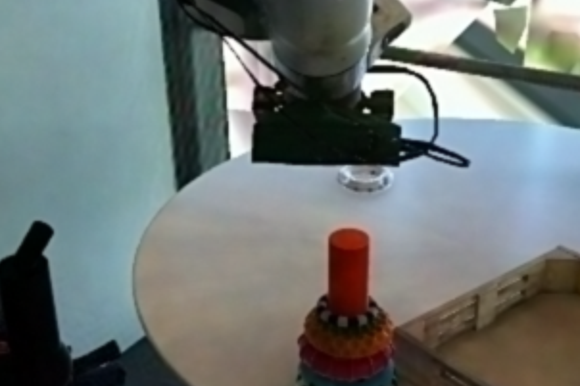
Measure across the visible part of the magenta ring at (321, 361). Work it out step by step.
Actual span ~ 8.7 cm
Edge pixels: (299, 353), (387, 363)
Span in pixels = sqrt((387 - 299)**2 + (363 - 353)**2) = 89 px
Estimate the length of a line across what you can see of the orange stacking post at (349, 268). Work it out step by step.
Actual span ~ 8.7 cm
Edge pixels: (349, 228), (349, 316)
Span in pixels = 316 - 228 = 88 px
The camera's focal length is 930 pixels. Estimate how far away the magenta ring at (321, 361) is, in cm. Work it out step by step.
Distance = focal length * actual span / span in pixels = 930 * 8.7 / 89 = 90.9 cm
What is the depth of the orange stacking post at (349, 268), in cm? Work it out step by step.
Distance = focal length * actual span / span in pixels = 930 * 8.7 / 88 = 91.9 cm
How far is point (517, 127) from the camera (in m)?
1.570
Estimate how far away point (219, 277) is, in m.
1.208
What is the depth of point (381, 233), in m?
1.284
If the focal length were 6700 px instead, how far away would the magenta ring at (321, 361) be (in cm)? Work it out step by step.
Distance = focal length * actual span / span in pixels = 6700 * 8.7 / 89 = 654.9 cm
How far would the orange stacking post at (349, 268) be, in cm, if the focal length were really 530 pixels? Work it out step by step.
Distance = focal length * actual span / span in pixels = 530 * 8.7 / 88 = 52.4 cm
